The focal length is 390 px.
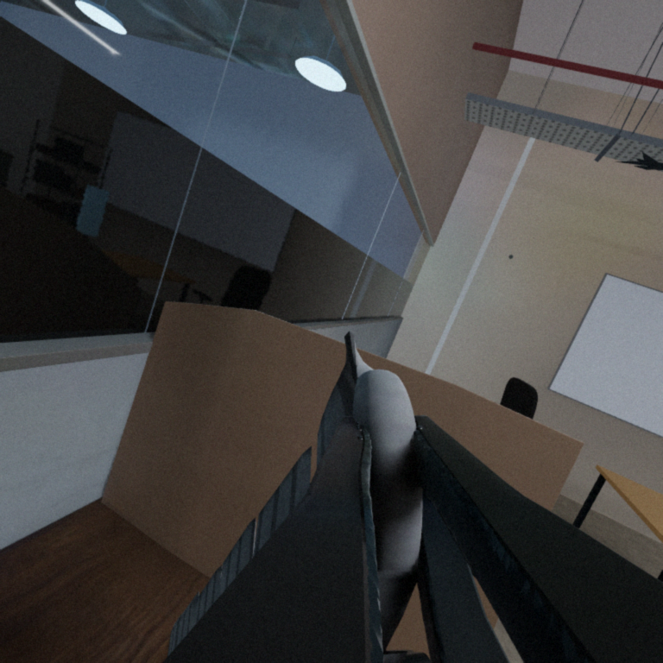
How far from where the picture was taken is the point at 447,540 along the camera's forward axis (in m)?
0.074

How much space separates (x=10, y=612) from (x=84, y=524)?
0.204 meters

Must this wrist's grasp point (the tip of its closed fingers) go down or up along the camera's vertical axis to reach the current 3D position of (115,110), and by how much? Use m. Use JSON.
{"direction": "up", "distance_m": 0.363}

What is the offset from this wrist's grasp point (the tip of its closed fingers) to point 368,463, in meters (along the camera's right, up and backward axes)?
(-0.005, 0.003, 0.027)

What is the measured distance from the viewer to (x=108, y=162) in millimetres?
627

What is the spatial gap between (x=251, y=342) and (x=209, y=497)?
331 mm

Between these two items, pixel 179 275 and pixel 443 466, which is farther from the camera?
pixel 179 275

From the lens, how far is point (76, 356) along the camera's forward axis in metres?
0.675

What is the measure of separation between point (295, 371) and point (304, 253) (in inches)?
31.89

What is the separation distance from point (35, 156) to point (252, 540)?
0.590 m

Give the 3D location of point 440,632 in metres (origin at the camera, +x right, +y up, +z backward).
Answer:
(0.018, -0.050, -0.065)

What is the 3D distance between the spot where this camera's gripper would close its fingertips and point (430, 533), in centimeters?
2.2

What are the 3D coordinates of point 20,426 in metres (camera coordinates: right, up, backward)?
(-0.502, -0.153, -0.635)

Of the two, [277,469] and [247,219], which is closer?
[277,469]

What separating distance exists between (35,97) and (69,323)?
0.345 m

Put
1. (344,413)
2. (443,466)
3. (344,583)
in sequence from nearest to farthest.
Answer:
(344,583) → (443,466) → (344,413)

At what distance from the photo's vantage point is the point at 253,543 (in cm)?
21.6

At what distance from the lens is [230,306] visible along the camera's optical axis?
1.134m

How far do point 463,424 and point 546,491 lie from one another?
0.162 meters

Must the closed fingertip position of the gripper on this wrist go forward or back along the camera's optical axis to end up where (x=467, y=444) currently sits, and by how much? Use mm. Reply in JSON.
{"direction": "forward", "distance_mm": 567}

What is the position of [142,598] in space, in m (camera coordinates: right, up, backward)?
(-0.341, -0.484, -0.712)

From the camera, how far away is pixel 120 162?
0.646 metres

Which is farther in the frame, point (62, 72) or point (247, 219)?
point (247, 219)

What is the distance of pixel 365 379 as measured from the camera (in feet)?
0.293

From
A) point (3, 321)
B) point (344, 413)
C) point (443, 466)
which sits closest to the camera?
point (443, 466)

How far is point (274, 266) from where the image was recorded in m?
1.285

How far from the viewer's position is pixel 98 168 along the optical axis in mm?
617
